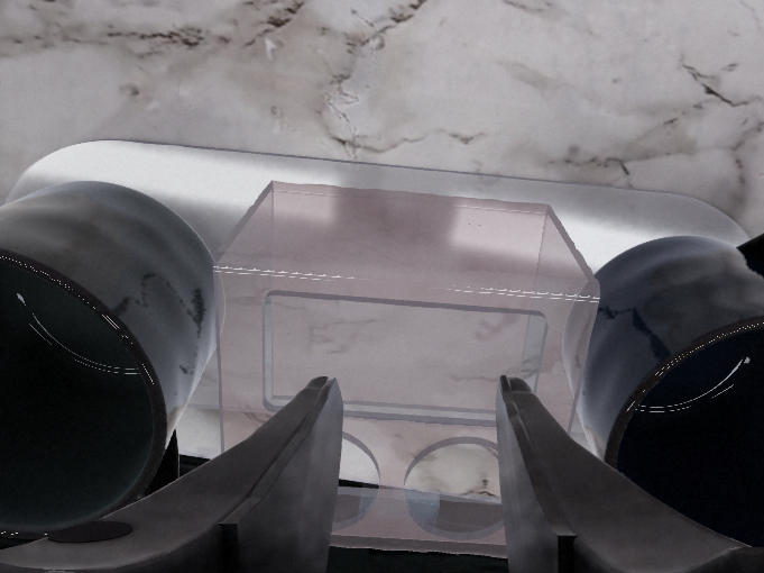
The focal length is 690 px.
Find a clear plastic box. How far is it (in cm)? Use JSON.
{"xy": [404, 311], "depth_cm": 26.8}
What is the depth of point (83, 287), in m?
0.173
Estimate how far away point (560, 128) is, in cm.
25.0
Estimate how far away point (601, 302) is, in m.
0.238
